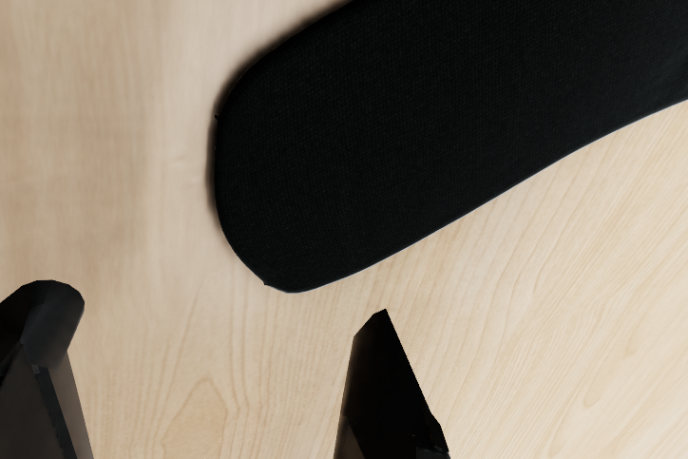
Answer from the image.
Relative to my fingers, the spot at pixel (562, 386) is on my right.
In camera coordinates, the spot at pixel (562, 386) has a depth of 310 millimeters.
